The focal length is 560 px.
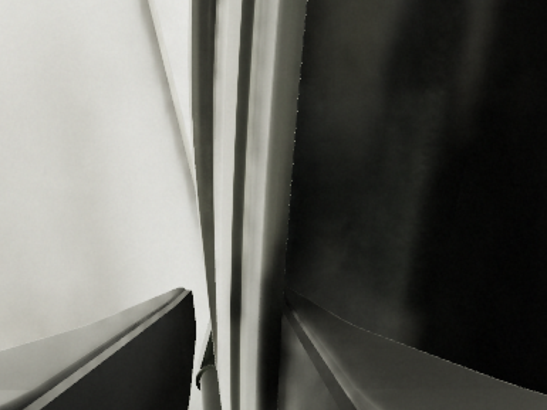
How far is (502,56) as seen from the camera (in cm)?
8.3

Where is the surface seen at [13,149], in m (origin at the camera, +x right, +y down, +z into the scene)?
(-0.240, -0.051, 0.509)

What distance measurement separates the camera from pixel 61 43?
20.16 inches

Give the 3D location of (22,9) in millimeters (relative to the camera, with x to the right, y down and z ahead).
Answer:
(-223, -173, 488)

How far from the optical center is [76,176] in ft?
1.789

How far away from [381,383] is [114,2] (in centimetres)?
55.7

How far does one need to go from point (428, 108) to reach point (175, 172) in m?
0.528

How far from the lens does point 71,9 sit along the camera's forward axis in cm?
51.0

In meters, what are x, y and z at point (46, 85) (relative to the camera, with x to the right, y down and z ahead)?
(-0.211, -0.111, 0.513)

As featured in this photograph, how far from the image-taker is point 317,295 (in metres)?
0.102

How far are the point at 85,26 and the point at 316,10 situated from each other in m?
0.492

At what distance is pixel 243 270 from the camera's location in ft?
0.303

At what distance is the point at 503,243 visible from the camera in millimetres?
87

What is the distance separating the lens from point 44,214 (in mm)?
537

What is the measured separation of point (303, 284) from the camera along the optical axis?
0.331ft
